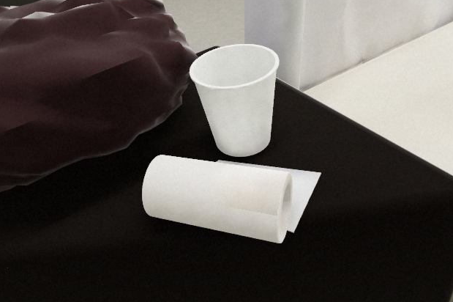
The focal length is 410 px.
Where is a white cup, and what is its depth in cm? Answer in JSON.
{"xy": [242, 112], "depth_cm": 33.9}
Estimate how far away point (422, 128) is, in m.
0.52
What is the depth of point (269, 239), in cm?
27.9
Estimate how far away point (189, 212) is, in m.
0.30
